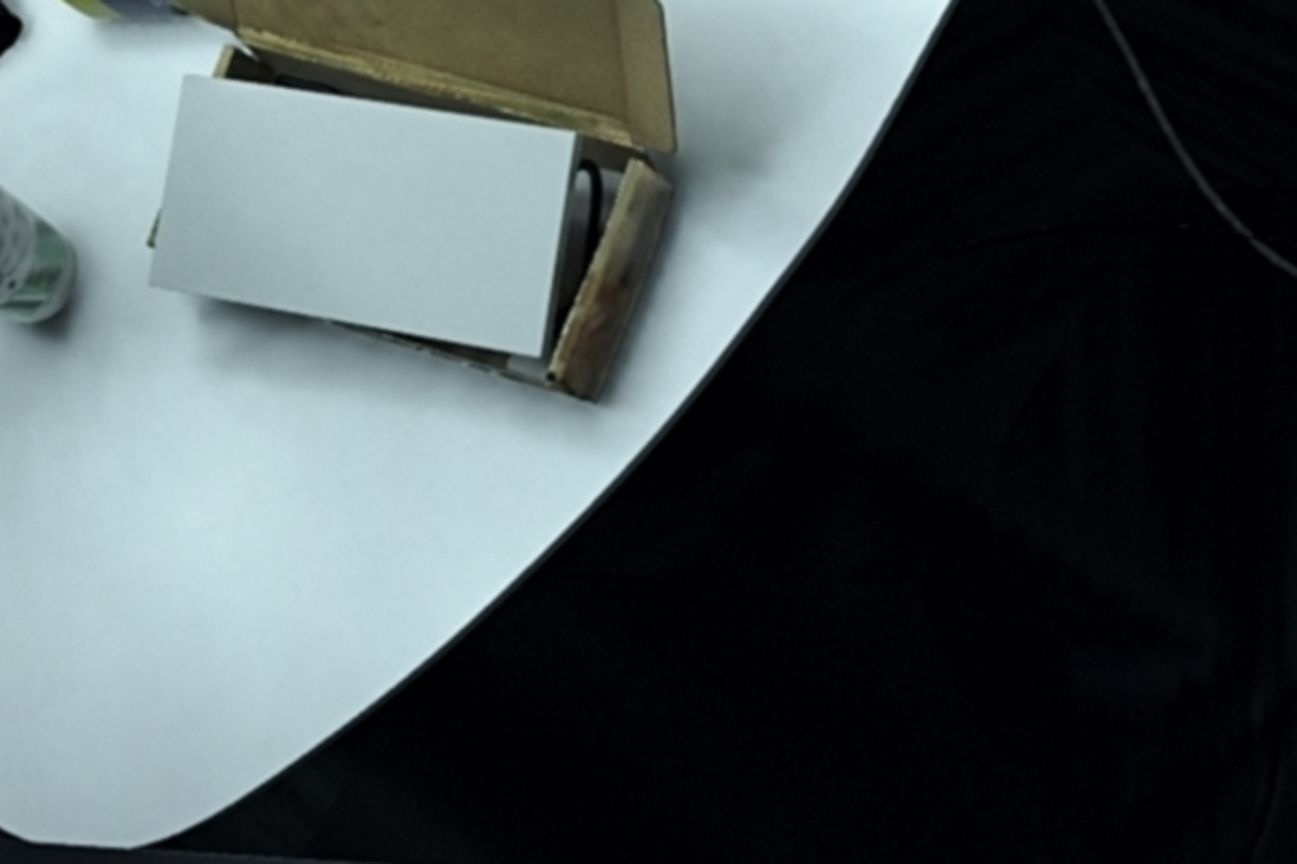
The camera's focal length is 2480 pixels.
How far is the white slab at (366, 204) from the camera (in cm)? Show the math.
True span ≈ 11.3 cm
Edges: (347, 322), (384, 104)
Span in the image = √((384 − 347)² + (322 − 104)²) = 221 px
Distance = focal length × true span / span in the image = 2480 × 11.3 / 221 = 126.8 cm
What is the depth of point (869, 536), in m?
1.96
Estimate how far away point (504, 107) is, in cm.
127.7
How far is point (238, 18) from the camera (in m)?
1.35
